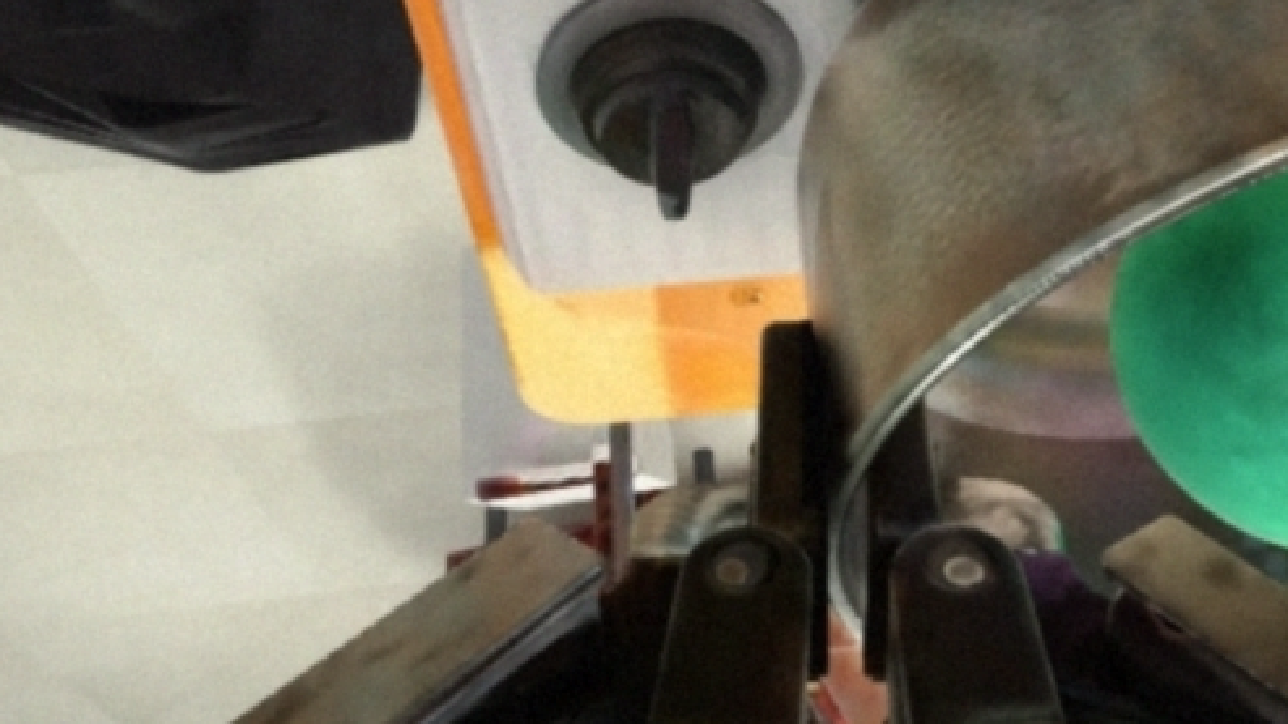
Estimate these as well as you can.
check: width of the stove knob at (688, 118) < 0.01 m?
no
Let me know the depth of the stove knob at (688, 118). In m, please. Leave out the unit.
0.234
